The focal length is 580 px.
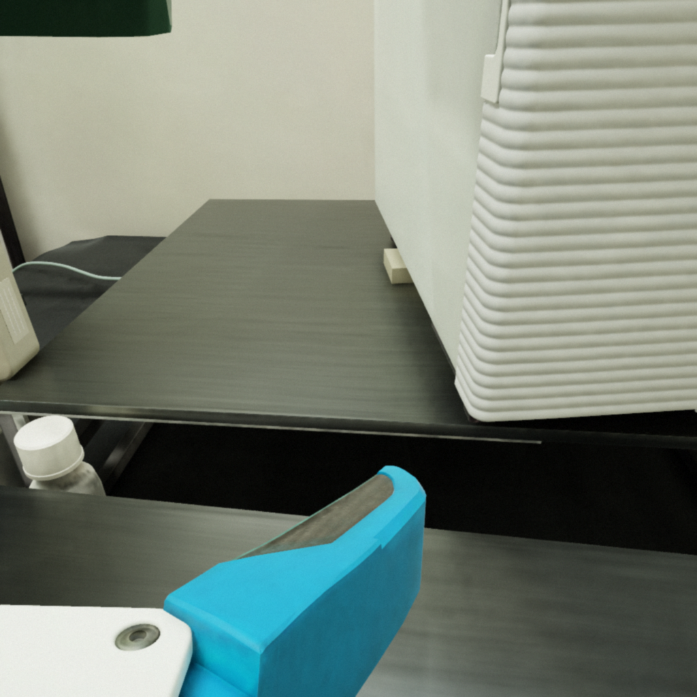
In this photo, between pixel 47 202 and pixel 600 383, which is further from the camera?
pixel 47 202

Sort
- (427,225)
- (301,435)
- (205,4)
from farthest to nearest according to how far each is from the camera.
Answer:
(205,4) → (301,435) → (427,225)

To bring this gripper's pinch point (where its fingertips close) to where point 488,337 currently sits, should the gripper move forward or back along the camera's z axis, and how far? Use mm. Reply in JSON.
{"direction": "forward", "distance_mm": 100}

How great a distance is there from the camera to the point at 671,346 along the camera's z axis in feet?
0.981

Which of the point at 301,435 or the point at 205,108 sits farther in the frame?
the point at 205,108

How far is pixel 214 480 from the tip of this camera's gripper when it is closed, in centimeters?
40.7

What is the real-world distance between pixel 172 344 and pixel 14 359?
116 millimetres

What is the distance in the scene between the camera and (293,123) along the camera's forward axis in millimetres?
1083

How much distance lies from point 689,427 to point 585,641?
0.173 metres

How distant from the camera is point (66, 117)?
113.6 centimetres

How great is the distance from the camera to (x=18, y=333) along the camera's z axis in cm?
44.1

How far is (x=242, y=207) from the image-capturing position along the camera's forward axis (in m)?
0.822

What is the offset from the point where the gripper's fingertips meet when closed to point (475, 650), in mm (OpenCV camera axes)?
(116, 95, 71)

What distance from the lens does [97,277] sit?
96.6cm

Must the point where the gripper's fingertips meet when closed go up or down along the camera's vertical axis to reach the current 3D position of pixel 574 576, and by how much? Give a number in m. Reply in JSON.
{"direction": "down", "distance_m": 0.074}

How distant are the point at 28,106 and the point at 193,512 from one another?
1119 mm

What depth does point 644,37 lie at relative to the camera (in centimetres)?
22.4

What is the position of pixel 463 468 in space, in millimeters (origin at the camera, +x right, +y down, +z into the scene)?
(116, 122, 584)

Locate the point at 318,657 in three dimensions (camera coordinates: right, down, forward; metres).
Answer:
(-0.006, 0.059, 0.111)

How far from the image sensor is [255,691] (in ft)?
0.315

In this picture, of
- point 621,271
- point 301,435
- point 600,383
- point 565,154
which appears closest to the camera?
point 565,154

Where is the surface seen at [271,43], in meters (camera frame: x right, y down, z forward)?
(-0.135, -0.539, 1.020)

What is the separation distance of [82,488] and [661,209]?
0.377 meters

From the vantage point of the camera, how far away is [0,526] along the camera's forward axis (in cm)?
33.5

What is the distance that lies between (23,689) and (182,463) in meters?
0.531

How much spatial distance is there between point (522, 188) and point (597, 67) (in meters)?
0.053

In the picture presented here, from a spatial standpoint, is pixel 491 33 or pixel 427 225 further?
pixel 427 225
